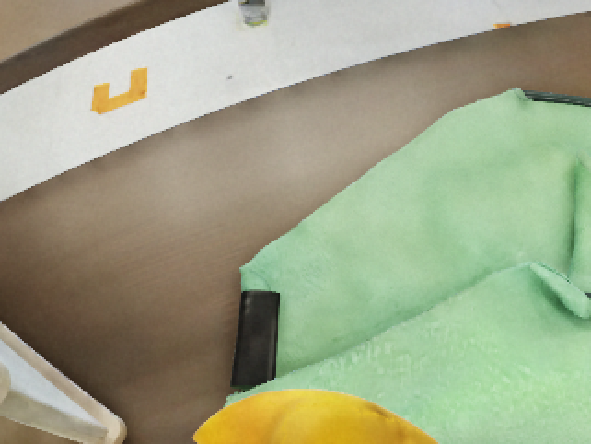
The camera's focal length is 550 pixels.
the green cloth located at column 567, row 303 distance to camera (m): 0.224
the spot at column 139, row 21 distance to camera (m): 0.203
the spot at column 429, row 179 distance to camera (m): 0.291
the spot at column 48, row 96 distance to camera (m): 1.402
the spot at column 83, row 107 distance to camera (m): 1.357
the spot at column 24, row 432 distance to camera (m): 0.237
